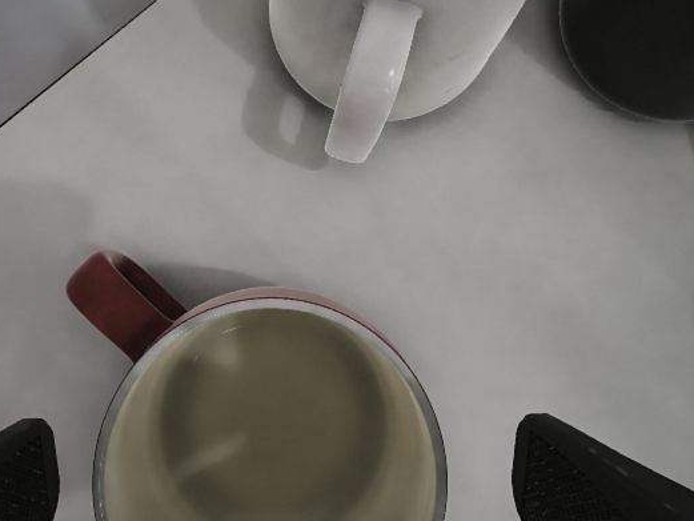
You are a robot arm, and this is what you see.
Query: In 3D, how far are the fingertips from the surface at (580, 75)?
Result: 206 mm.
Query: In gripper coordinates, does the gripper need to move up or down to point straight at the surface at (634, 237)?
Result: It's up in the gripper's frame.
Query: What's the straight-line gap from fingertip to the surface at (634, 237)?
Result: That's about 181 mm.
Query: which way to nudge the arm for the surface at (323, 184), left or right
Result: Right!
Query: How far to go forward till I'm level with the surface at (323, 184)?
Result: 116 mm forward.
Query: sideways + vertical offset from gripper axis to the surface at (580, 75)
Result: You'd move 127 mm right and 90 mm up.
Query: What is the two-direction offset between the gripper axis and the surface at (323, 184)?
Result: It's 16 mm right and 46 mm up.
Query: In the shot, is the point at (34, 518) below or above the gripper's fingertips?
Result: The point at (34, 518) appears below the gripper's fingertips in the shot.
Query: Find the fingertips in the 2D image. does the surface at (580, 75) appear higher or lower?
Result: The surface at (580, 75) is higher in the 2D image.
